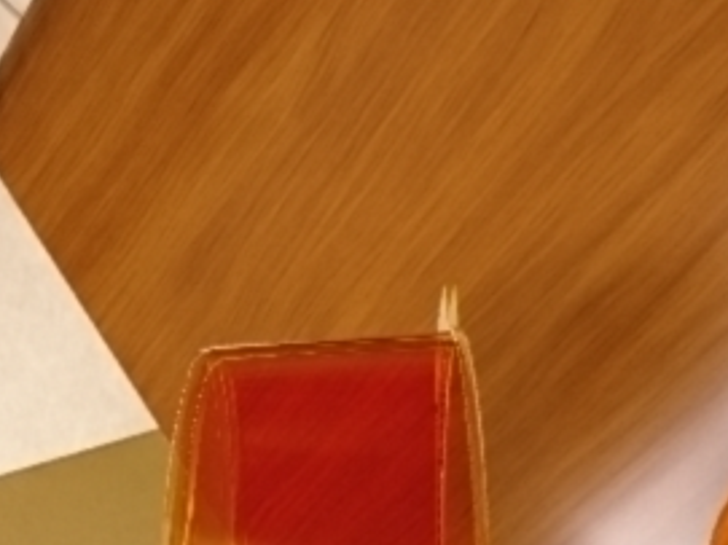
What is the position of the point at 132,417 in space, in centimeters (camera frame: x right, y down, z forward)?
(-24.6, 15.3, 130.5)

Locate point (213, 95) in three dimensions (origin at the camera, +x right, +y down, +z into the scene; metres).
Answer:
(-0.038, -0.045, 0.303)

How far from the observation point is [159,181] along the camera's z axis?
0.318 metres

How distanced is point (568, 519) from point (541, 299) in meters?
0.045

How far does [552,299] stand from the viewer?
25.0 centimetres

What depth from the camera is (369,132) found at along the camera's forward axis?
0.899 feet

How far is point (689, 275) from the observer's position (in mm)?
231

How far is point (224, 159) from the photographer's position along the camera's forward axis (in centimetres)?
30.3

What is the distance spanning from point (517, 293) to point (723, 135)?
55 millimetres

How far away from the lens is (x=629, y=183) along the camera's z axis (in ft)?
0.775

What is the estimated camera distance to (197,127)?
12.11 inches

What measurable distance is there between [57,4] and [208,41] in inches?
2.41

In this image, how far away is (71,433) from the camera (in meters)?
1.372

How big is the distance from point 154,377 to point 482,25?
0.135 metres

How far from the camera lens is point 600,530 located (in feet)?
0.816

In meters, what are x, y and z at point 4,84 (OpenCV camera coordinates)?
(-0.107, -0.056, 0.355)
